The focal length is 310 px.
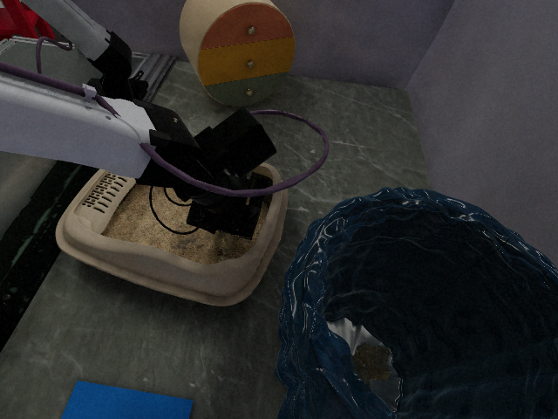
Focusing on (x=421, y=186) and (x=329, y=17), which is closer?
(x=421, y=186)

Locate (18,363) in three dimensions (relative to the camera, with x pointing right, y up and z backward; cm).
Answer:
(-37.4, -22.1, -42.3)

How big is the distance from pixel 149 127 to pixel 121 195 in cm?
31.4

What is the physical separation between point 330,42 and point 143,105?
74.3 cm

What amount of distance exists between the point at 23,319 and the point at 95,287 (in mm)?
108

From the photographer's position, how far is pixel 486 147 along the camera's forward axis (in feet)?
1.848

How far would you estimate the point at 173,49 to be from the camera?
37.11 inches

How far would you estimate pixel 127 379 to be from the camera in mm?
429

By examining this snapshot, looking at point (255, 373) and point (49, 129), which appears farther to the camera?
point (255, 373)

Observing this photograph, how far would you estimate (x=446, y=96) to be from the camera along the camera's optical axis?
74.0 cm

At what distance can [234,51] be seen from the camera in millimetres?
699

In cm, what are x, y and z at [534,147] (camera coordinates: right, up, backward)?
(35.2, 8.5, -45.5)

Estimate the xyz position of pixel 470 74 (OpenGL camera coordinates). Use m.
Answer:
(0.389, 0.276, -0.665)

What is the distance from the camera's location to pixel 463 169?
2.028 ft

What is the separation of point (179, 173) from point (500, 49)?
2.037 feet

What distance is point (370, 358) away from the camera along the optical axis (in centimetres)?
45.8

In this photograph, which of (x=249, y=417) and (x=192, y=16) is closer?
(x=249, y=417)

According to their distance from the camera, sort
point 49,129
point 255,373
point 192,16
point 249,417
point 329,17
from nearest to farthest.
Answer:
point 49,129
point 249,417
point 255,373
point 192,16
point 329,17

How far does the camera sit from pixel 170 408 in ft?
1.351

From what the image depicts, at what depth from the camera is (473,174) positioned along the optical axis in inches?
22.96

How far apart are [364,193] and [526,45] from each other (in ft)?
1.133

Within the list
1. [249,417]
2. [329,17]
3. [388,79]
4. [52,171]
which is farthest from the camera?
[388,79]

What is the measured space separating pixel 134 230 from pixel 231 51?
447 millimetres
